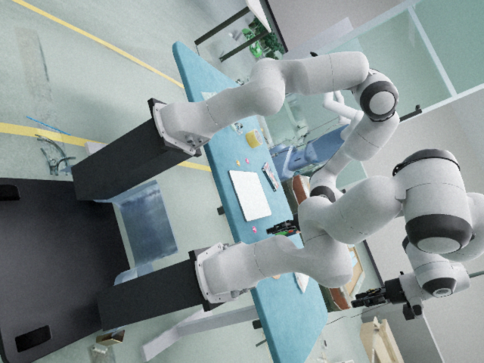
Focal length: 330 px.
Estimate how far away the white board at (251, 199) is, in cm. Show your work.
True size ≈ 23.0 cm
Endpoints: (241, 170), (258, 219)
Size in pixels = √((258 - 241)² + (219 - 170)²) = 52 px
Depth = focal length · true size / size in pixels = 330 · 23.0 / 52 = 146.0 cm
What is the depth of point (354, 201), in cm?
68.6
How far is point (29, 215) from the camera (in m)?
1.26
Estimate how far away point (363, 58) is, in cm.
92.4
